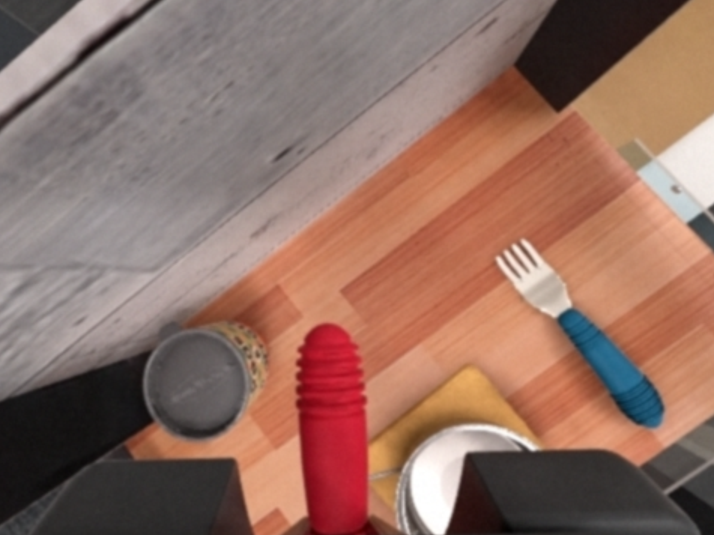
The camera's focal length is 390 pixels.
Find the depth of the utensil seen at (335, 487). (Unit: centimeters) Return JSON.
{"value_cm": 12.7}

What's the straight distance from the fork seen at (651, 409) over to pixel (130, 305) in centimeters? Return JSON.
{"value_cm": 31.0}

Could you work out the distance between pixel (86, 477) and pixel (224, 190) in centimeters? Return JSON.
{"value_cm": 11.3}

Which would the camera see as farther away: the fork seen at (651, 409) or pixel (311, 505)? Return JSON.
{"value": "fork seen at (651, 409)"}

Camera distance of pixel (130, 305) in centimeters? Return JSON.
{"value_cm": 17.8}

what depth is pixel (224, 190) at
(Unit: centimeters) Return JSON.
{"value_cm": 14.1}

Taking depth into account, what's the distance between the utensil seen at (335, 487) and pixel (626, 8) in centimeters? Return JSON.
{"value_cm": 24.4}

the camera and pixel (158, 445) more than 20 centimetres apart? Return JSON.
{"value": true}

